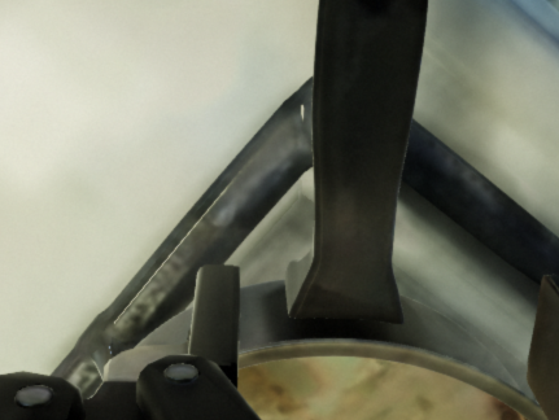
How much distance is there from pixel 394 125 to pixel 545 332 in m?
0.063

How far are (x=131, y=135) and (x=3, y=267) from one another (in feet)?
0.205

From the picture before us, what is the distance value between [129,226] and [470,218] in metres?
0.108

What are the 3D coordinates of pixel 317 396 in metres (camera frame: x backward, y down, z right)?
(-0.286, 0.057, 0.012)

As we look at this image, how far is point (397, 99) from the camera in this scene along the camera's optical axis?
0.205m

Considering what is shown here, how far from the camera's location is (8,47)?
0.904 feet

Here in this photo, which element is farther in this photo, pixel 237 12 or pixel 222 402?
pixel 237 12

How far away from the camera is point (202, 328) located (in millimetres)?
139

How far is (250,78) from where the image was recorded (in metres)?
0.281

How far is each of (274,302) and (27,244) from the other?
0.305 ft

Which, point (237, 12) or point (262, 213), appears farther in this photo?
point (262, 213)

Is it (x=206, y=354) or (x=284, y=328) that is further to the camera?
(x=284, y=328)

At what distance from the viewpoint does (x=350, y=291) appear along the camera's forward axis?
223mm

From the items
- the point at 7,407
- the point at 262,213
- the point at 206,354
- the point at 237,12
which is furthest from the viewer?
the point at 262,213

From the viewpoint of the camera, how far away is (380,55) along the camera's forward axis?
0.201 m

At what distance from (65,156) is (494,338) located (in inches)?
6.56

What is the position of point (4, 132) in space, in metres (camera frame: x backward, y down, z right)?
(-0.285, -0.024, -0.084)

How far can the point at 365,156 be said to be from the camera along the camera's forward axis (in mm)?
210

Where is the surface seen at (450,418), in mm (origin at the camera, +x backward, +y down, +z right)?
(-291, 65, 53)

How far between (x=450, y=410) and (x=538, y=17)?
4.79 inches

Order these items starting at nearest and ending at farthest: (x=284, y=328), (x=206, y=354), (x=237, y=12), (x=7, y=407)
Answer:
(x=7, y=407)
(x=206, y=354)
(x=284, y=328)
(x=237, y=12)

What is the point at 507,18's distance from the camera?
27.3cm

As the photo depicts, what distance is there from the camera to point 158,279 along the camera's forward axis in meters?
0.297
